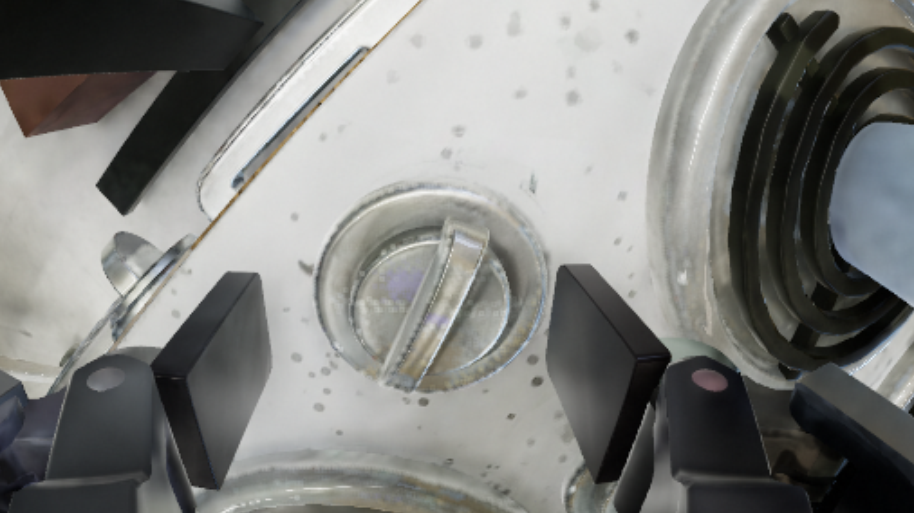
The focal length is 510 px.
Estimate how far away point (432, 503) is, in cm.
11.9
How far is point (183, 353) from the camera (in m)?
0.06
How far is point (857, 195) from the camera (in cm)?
8.3
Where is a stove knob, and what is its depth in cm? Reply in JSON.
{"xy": [452, 284], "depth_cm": 9.4}
